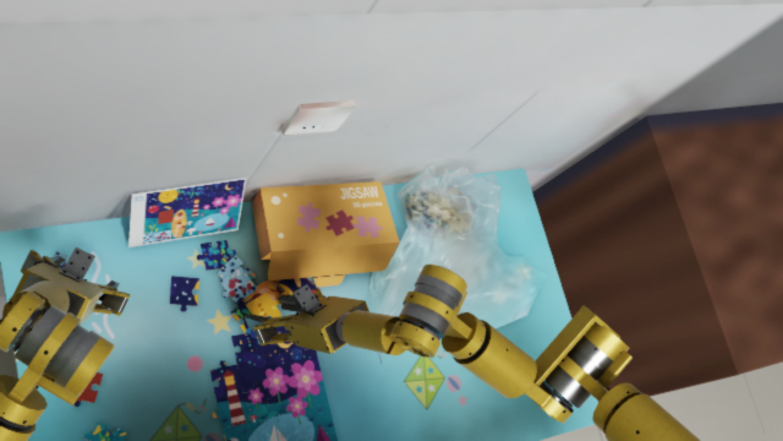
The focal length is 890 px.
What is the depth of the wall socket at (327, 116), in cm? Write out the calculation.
True size ≈ 8.5 cm
Opposite edges: (288, 120), (349, 114)
Size in the image = √((349 - 288)² + (120 - 114)²) = 61 px
Depth = focal length × true size / size in the image = 890 × 8.5 / 61 = 124.0 cm
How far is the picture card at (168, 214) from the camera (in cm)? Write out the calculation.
True size ≈ 17.8 cm
Opposite edges: (129, 220), (242, 204)
Size in the image = √((242 - 129)² + (220 - 204)²) = 114 px
Depth = focal length × true size / size in the image = 890 × 17.8 / 114 = 139.0 cm
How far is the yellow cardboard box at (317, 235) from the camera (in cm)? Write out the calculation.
True size ≈ 23.6 cm
Opposite edges: (258, 239), (396, 231)
Size in the image = √((396 - 258)² + (239 - 231)²) = 138 px
Depth = focal length × true size / size in the image = 890 × 23.6 / 138 = 152.2 cm
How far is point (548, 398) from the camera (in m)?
1.23
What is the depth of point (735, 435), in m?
2.69
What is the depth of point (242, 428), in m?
1.37
